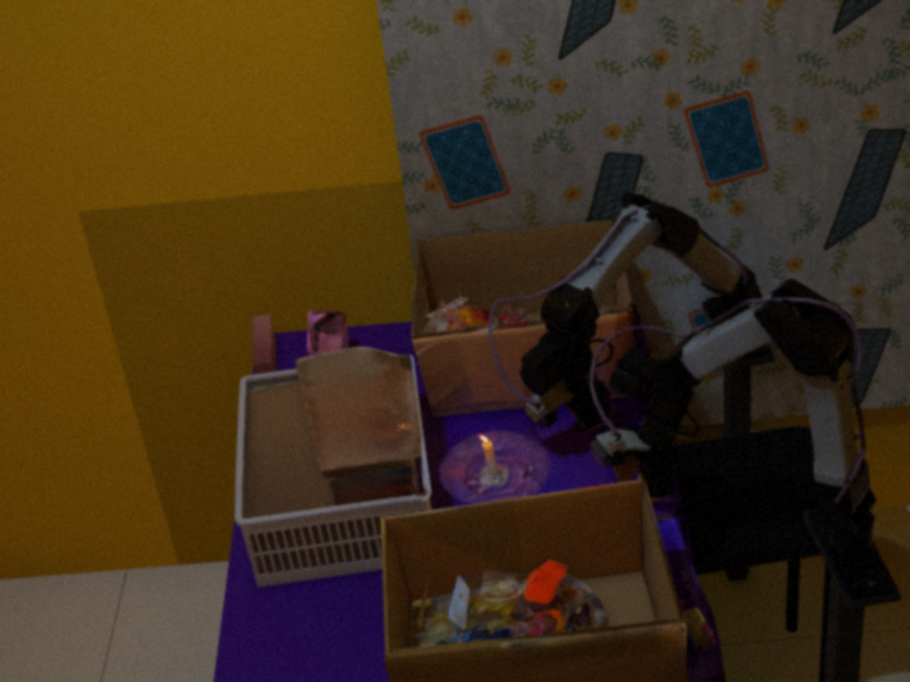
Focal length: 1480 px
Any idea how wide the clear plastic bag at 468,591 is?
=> It's about 0.10 meters across.
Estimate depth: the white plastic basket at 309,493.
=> Roughly 2.35 meters from the viewpoint.
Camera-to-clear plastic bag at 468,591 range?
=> 2.19 meters from the camera.
